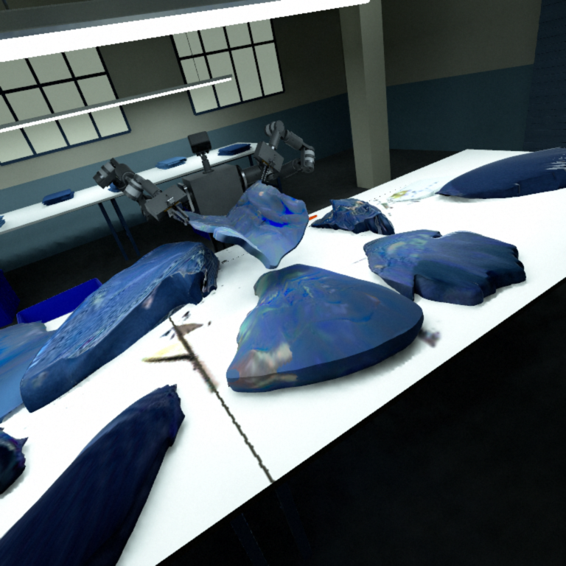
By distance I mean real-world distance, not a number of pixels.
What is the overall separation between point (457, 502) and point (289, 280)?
1112mm

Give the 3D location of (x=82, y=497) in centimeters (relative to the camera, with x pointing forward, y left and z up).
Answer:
(71.9, 41.4, -44.3)

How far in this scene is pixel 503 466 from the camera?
146.5 centimetres

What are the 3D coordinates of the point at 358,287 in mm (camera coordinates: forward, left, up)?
(1232, -268, -14)

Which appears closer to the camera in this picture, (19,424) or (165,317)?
(19,424)

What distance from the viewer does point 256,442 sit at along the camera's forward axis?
0.828 metres

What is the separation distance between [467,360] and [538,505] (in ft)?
2.575

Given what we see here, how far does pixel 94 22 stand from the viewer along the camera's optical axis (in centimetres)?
77.9

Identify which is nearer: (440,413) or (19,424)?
(19,424)

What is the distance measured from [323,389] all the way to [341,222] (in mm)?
1046

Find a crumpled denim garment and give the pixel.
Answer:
[347, 211]

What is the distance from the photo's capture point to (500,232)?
1438 millimetres

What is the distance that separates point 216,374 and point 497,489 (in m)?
1.246

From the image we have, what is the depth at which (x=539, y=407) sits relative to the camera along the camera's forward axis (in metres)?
1.651

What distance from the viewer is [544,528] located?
1.257m

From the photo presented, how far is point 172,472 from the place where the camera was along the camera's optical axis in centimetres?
80.8

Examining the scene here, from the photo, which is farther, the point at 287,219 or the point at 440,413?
the point at 440,413

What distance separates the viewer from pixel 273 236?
4.756 ft
